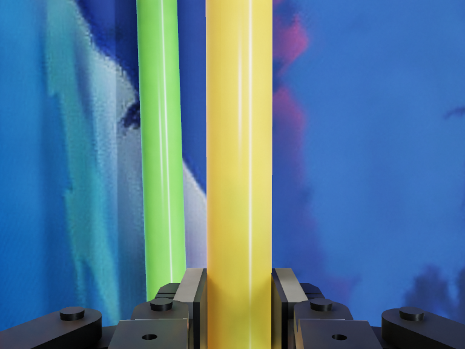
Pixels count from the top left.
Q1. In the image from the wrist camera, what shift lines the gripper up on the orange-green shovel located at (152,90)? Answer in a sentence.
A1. The offset is 1.5 inches left and 2.9 inches up.

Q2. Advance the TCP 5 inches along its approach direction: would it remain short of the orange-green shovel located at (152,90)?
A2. no

